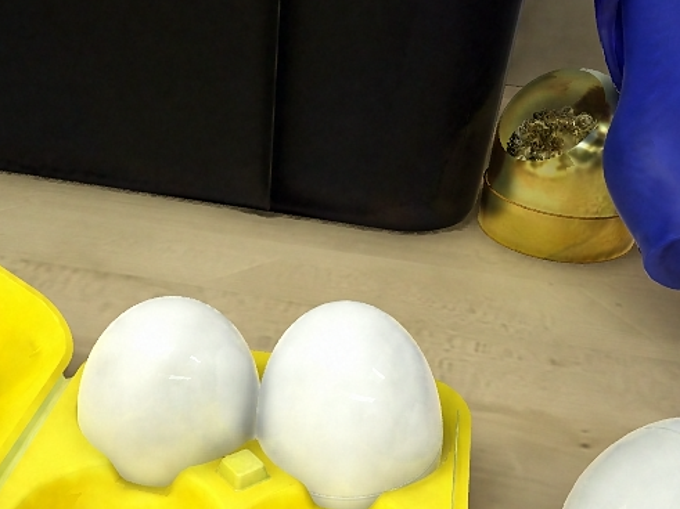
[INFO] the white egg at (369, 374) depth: 23.5 centimeters
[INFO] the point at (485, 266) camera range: 42.3 centimeters
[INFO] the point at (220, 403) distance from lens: 24.0 centimeters
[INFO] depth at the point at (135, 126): 44.2 centimeters
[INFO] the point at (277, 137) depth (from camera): 43.2 centimeters
